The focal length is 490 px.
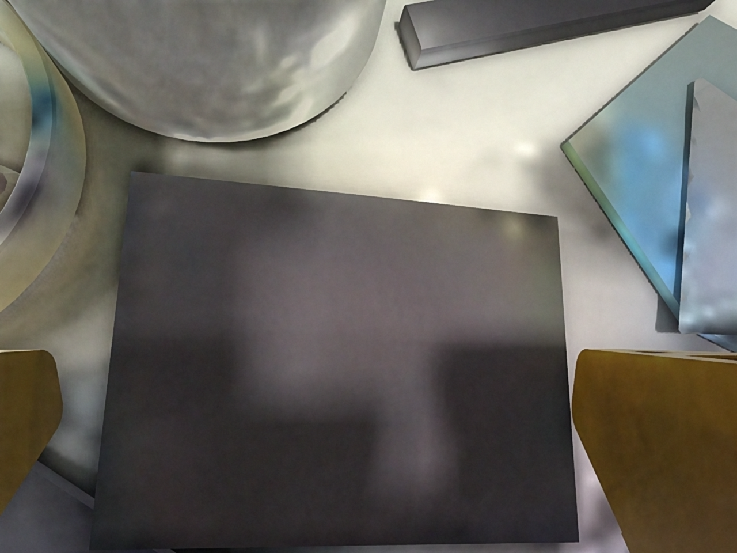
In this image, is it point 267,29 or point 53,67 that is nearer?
point 267,29

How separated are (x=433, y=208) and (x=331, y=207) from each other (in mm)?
22

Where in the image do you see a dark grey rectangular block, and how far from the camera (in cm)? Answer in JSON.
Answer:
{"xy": [250, 313], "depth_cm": 9.6}

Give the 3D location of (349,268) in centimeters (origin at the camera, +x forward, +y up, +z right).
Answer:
(10.0, 0.2, -0.4)

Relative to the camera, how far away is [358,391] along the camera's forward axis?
0.315 ft

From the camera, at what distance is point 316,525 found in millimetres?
90

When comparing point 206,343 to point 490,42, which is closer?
point 206,343

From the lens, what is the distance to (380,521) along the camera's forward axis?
0.09 m

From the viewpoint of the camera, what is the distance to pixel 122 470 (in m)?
0.09

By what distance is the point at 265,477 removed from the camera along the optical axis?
0.296 ft

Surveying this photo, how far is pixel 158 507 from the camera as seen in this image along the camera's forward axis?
0.09 meters

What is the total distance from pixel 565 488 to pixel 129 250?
0.10m

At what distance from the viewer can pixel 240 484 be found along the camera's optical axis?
8.9 centimetres

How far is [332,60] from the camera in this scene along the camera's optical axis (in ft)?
0.34

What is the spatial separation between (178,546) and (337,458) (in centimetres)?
3.1

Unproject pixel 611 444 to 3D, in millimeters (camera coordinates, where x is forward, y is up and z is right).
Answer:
(78, -26, 38)
